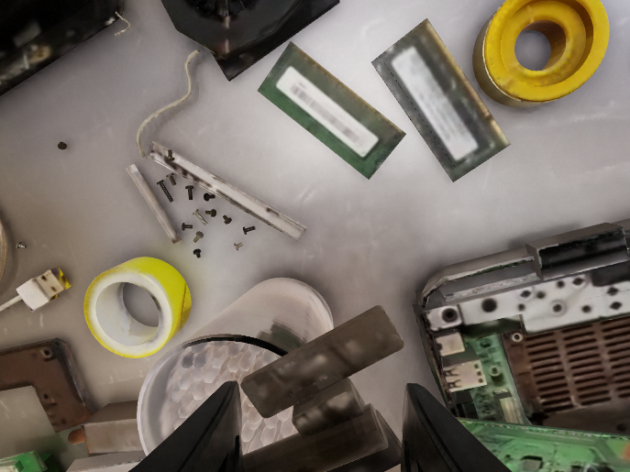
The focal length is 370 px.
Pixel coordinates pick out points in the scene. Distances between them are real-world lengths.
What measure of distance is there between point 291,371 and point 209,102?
14.2 cm

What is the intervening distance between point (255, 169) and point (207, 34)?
63 mm

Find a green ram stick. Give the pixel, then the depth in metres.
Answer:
[317, 115], 0.173 metres

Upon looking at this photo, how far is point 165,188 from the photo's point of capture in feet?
0.621

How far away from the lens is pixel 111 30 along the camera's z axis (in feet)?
0.585

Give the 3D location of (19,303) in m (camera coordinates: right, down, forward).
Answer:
(-0.178, 0.041, 0.218)

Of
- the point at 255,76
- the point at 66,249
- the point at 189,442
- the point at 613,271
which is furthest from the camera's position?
the point at 66,249

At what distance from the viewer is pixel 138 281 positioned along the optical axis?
18.0cm

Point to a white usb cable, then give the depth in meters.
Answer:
(36,295), 0.205 meters

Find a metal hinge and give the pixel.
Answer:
(353,451)

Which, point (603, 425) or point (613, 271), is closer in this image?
point (613, 271)

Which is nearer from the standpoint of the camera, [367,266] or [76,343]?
[367,266]

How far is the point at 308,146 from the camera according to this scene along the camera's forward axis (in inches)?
7.06

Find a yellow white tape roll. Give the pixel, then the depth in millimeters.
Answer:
[109,310], 196 millimeters

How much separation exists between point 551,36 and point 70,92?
0.749 ft

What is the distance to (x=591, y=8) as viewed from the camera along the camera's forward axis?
5.51 inches

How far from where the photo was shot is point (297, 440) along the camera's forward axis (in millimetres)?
90

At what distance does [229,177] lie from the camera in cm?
18.7

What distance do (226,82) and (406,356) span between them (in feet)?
0.545

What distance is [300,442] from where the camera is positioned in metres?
0.089

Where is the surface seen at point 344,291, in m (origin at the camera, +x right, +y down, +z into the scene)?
(0.015, 0.029, 0.193)
